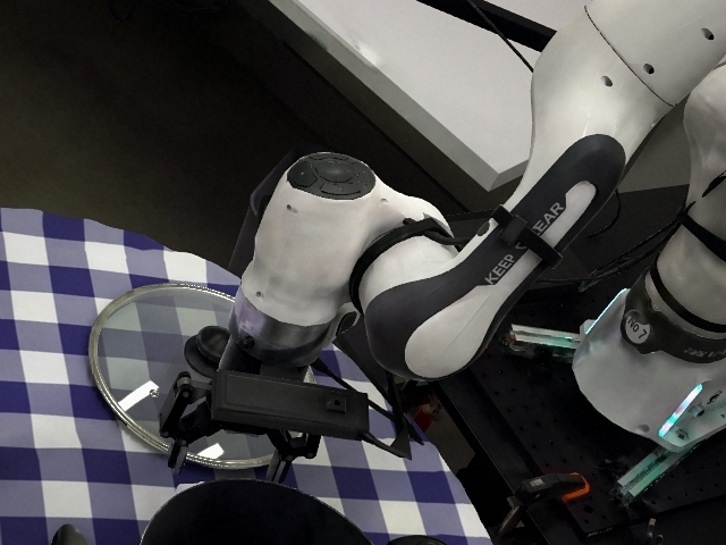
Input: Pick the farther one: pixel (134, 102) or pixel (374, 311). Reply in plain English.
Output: Of pixel (134, 102) and pixel (374, 311), the more distant from the viewpoint is pixel (134, 102).
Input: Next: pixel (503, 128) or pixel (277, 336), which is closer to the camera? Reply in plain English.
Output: Between pixel (277, 336) and pixel (503, 128), the nearer to the camera turns out to be pixel (277, 336).
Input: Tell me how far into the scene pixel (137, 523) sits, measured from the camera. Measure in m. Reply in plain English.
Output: The image puts pixel (137, 523) at a depth of 1.65 m.
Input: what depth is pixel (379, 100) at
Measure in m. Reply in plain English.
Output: Pixel (379, 100) has a depth from the camera of 3.34 m.
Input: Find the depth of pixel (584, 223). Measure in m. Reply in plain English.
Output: Seen from the camera, pixel (584, 223) lies at a depth of 1.43 m.
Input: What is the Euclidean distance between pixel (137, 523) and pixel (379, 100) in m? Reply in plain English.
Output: The segment joining pixel (137, 523) and pixel (379, 100) has a length of 1.80 m.
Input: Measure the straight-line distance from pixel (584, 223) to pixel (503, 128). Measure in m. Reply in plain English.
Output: The distance of pixel (584, 223) from pixel (503, 128) is about 0.92 m.
